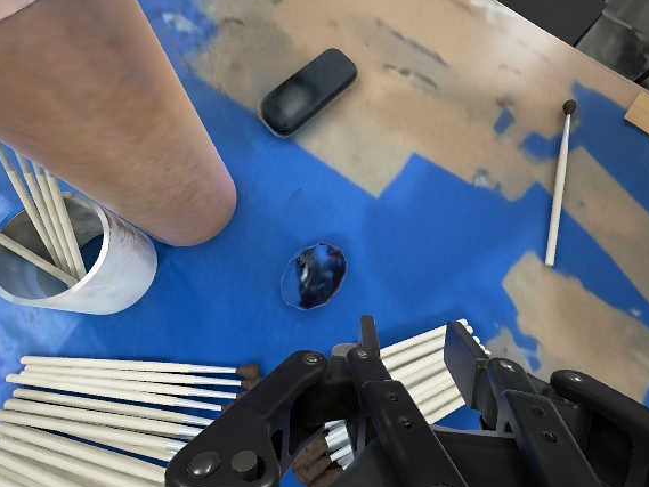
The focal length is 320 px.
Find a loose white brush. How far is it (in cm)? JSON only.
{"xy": [557, 197], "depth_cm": 31.6}
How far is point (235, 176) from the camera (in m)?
0.33
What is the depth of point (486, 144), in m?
0.34
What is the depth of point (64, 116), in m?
0.13
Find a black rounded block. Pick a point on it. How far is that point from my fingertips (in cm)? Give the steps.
Where the fingertips would meet: pixel (407, 335), depth ≈ 15.9 cm
Black rounded block: pixel (310, 87), depth ≈ 34.0 cm
Ahead = object depth - fingertip depth = 34.0 - 15.9 = 18.1 cm
Right of the fingertips ≈ -5.7 cm
Down from the fingertips ≈ -21.0 cm
Total distance = √(ahead² + right² + down²) = √(18.1² + (-5.7)² + (-21.0)²) = 28.3 cm
